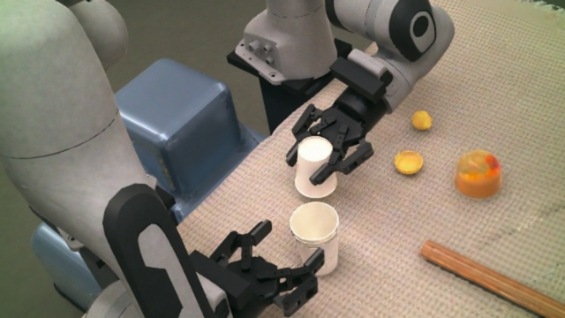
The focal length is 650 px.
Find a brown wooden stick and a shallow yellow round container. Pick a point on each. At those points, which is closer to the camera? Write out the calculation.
Brown wooden stick: pixel (507, 284), depth ≈ 90.8 cm
Shallow yellow round container: pixel (414, 159), depth ≈ 111.8 cm
Compare the depths: 90.8 < 111.8
Closer to the camera: brown wooden stick
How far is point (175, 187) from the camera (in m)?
1.305
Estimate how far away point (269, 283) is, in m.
0.839
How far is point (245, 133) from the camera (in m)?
1.430
